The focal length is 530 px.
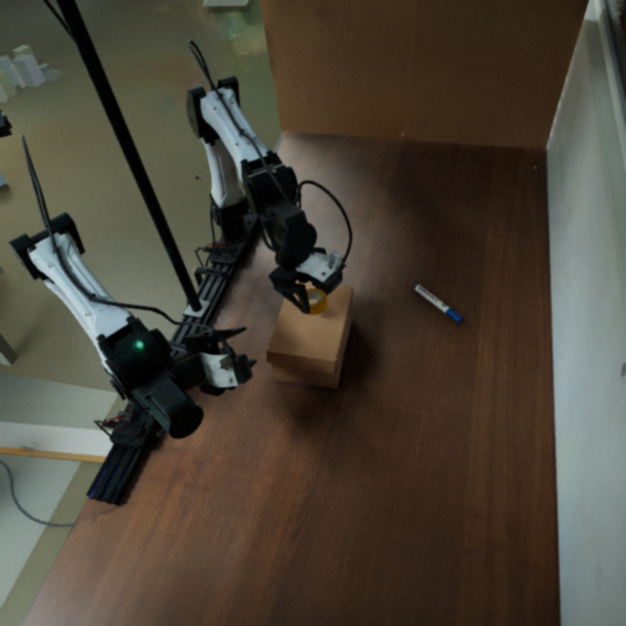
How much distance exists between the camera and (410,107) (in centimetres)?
155.5

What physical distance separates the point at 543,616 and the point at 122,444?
2.488 ft

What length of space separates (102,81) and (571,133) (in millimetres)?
999

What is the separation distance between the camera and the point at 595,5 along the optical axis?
50.99 inches

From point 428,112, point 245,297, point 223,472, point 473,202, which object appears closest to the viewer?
point 223,472

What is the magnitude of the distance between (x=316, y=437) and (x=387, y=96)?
1.048 meters

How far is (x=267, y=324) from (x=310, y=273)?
312 mm

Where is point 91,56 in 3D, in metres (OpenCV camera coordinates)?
(-0.326, -0.377, 0.778)

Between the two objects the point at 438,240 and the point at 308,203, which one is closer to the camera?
the point at 438,240

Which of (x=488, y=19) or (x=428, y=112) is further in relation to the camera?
(x=428, y=112)

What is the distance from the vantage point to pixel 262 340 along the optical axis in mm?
1172

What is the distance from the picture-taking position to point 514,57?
137.0cm

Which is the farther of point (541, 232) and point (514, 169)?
point (514, 169)

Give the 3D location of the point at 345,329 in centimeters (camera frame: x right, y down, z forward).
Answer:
(6.7, 3.3, 108.4)

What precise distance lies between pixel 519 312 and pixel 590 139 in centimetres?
37.0

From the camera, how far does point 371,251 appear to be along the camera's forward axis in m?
1.327

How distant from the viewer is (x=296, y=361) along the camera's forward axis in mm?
1021

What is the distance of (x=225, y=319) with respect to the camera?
1.223 meters

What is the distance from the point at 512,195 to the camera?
1422mm

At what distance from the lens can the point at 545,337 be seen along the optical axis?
3.636 ft

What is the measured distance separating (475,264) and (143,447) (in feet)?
2.768

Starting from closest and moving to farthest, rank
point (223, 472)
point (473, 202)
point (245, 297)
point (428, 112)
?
point (223, 472) → point (245, 297) → point (473, 202) → point (428, 112)

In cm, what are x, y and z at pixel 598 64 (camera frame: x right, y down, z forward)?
(59.8, -52.2, 111.0)
